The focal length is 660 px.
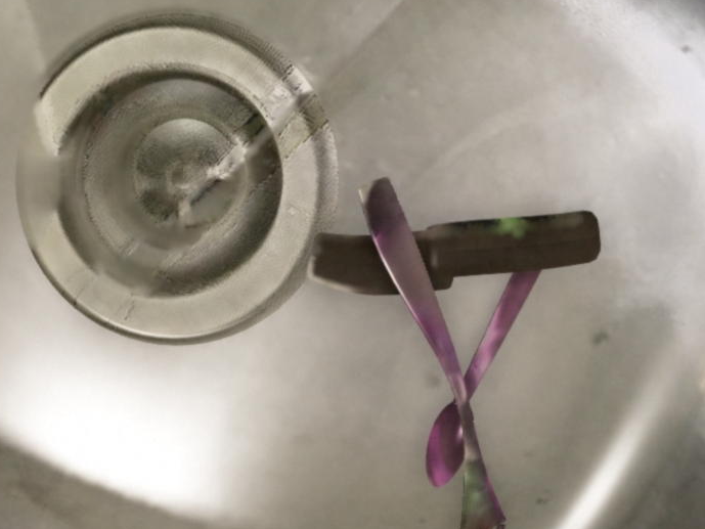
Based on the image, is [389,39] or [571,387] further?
[571,387]

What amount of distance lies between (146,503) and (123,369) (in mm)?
59

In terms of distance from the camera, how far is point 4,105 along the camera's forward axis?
22.6cm

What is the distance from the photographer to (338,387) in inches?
10.29

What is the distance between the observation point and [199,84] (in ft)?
0.816

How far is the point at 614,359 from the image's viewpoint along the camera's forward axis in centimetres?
26.8

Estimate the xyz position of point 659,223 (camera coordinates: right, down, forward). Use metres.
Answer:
(0.129, -0.017, 0.258)

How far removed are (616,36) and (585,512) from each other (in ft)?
0.690

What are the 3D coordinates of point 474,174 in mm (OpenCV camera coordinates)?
(47, -35, 250)

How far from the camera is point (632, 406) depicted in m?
0.271

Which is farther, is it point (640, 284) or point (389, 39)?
point (640, 284)

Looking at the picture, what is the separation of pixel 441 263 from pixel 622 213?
8.2cm

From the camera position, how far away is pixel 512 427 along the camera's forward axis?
0.270m

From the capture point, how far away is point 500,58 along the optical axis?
9.43 inches

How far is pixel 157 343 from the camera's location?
251 millimetres

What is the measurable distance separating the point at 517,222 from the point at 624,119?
65 mm
